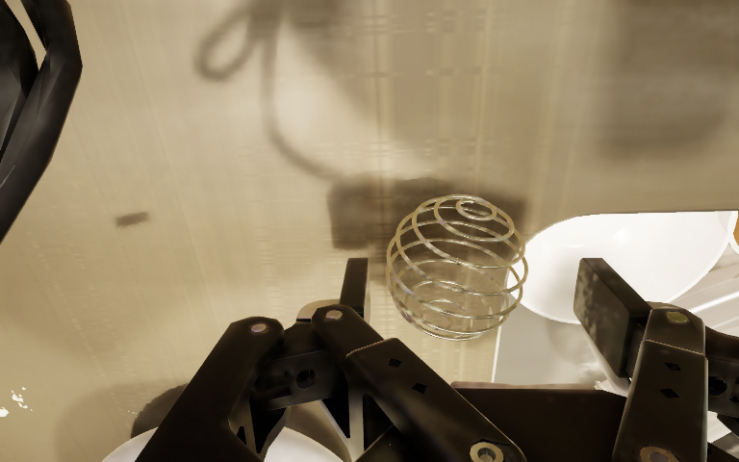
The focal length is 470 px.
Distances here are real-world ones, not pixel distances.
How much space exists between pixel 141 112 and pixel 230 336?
0.11 metres

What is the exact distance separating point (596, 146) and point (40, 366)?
0.966 ft

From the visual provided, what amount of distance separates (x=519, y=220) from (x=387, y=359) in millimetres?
120

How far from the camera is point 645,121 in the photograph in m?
0.17

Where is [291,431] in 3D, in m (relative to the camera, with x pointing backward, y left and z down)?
(-0.235, 0.040, 0.101)

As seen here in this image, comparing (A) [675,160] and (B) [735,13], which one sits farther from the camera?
(A) [675,160]

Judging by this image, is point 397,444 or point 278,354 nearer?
point 397,444

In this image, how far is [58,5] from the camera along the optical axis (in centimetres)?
7.1

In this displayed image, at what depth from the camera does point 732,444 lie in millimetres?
512

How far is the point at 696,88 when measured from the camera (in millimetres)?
163

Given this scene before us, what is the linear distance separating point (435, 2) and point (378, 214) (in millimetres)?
82

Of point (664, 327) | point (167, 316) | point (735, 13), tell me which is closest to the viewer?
point (664, 327)

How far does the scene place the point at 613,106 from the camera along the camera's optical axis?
6.58 inches

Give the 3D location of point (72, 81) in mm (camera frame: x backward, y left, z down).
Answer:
(-77, 49, -25)

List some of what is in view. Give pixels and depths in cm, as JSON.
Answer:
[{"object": "silver spring", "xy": [461, 196], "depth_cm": 16.9}]

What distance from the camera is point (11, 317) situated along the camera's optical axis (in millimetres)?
234

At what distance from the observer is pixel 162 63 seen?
6.48 inches

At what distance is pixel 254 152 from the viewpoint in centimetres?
18.2
